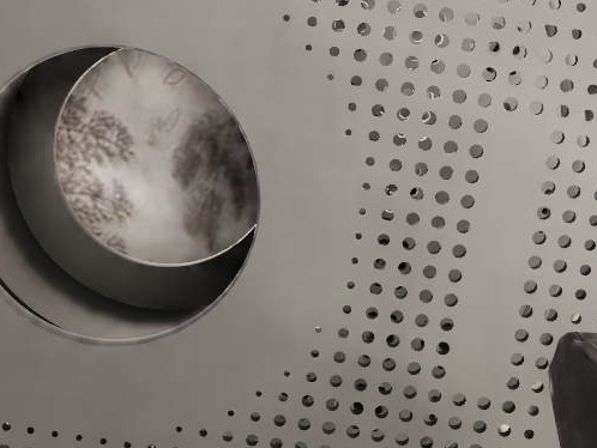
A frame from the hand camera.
Find the depth of the spot at pixel (x=296, y=225). A rough figure will do. -> Around 8 in.
Depth reading at the spot at pixel (x=488, y=325)? A rough figure will do. -> Close to 8 in.
What's the distance to the spot at pixel (x=118, y=76) from the camera position? A rough figure will do. -> It's about 10 in away.
Tell me the distance from the camera to the spot at pixel (x=540, y=204). A rough figure will do. -> Approximately 8 in.
What distance is the spot at pixel (x=66, y=399) from the camera at? A rough figure will do. -> Depth: 8 in.
How far away does the spot at pixel (x=242, y=188) sit from the point where this was shot? A rough figure will do. -> 10 in or so.
